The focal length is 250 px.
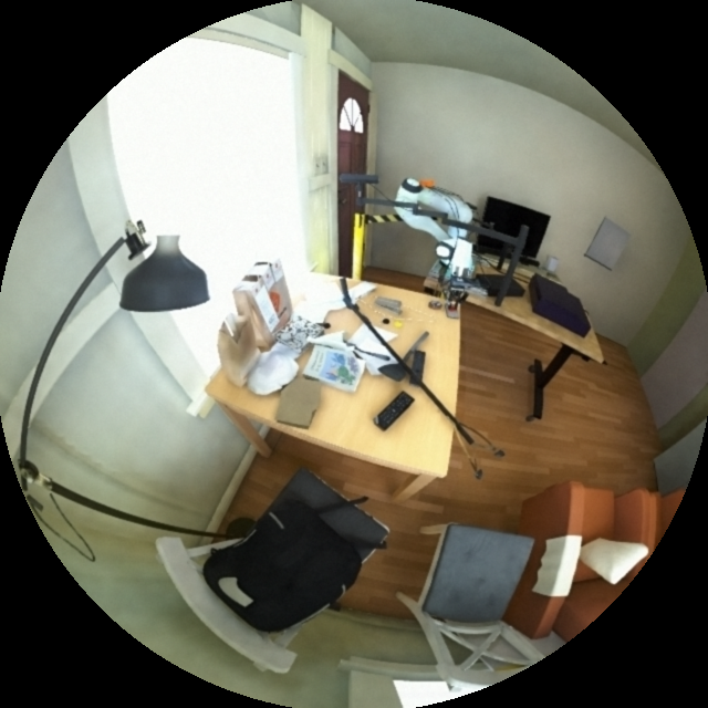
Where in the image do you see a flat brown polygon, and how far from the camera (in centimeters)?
[306, 393], 81.0 centimeters

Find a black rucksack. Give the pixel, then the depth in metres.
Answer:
(281, 576), 0.429 metres

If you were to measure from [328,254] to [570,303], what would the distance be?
1701mm

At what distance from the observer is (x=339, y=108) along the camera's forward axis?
110.1 centimetres

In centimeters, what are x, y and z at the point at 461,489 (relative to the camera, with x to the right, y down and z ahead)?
(65.3, 82.0, 124.5)

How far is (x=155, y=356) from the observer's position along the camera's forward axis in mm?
624

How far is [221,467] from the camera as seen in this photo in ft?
3.570

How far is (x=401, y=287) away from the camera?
2.638 meters

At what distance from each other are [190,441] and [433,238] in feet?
9.019

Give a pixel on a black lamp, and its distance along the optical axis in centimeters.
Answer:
(159, 290), 31.3 centimeters

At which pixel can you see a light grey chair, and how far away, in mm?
(423, 616), 481 mm

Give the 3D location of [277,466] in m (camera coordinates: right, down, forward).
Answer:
(-0.466, 0.681, 1.346)

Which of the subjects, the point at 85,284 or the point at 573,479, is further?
the point at 573,479

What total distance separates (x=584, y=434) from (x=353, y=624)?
86.23 inches

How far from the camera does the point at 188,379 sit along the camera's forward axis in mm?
775

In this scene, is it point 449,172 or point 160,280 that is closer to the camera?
point 160,280

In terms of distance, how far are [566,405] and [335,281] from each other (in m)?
2.187

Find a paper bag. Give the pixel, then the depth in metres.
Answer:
[254, 301], 0.821 metres

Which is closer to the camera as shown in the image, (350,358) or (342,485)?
(350,358)

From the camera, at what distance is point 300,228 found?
1.254 m

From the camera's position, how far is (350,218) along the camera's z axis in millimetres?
2019

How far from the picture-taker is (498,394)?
170.4 centimetres
